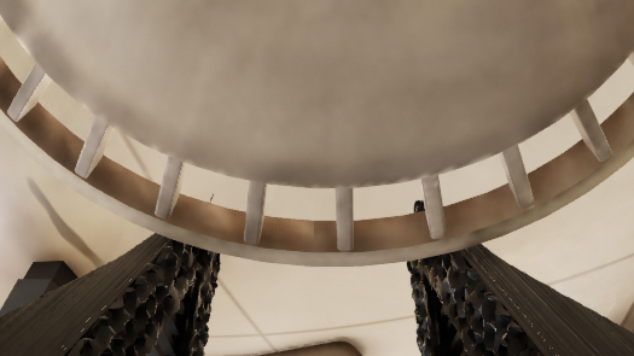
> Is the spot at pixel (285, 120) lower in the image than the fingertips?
no
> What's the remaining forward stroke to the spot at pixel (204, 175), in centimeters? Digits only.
6.8
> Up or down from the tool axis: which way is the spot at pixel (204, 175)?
down
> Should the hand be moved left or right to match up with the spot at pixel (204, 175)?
left
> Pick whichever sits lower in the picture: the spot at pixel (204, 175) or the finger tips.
the finger tips
